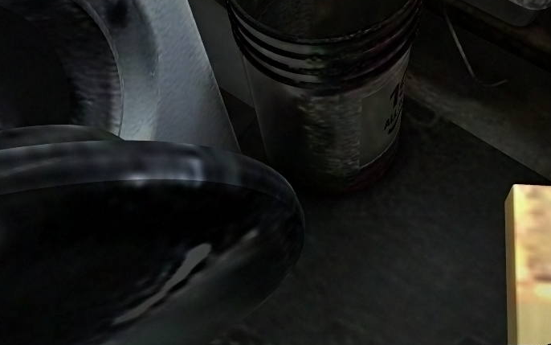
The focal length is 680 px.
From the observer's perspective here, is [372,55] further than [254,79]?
No

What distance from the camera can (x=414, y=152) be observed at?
1.234m

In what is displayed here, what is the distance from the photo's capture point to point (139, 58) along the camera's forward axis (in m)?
0.779

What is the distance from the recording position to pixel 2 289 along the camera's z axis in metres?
0.439

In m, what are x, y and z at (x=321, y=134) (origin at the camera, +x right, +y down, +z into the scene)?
(0.068, -0.056, 1.013)

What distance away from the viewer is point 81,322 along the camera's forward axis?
0.531 meters

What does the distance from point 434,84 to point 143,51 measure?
0.687 m

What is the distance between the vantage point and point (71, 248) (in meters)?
0.435

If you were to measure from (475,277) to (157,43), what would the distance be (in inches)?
25.98

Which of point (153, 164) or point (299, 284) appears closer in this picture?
point (153, 164)

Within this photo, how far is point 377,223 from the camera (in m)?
1.186

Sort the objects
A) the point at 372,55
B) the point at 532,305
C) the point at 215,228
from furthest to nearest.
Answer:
the point at 372,55 > the point at 215,228 > the point at 532,305

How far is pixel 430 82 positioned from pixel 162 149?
37.23 inches

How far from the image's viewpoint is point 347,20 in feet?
3.753

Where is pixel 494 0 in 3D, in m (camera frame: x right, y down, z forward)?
(0.330, -0.260, 1.045)

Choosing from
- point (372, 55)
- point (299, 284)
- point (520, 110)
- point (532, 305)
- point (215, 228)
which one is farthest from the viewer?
point (520, 110)

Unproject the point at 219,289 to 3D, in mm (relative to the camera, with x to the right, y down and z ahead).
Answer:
(-50, 105, 609)

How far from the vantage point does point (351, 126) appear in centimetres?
99.9

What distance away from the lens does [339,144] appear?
1.040m

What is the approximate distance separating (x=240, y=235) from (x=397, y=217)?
69.6 centimetres

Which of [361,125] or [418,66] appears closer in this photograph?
[361,125]

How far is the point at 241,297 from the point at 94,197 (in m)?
0.287

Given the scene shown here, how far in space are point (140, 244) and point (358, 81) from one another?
490 millimetres
